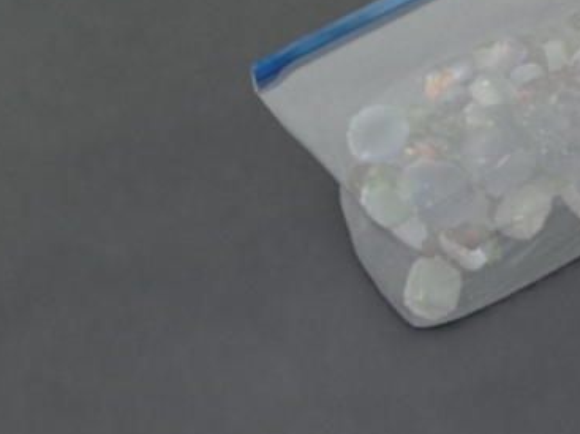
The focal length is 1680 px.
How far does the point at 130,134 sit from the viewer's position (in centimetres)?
70.0

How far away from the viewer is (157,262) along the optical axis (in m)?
0.662

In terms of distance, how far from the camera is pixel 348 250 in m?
0.650

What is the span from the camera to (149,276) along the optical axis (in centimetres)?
65.8

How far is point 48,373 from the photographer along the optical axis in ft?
2.102

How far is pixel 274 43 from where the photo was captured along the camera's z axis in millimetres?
717

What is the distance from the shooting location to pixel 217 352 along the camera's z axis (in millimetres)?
634

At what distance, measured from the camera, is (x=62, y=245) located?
26.52 inches
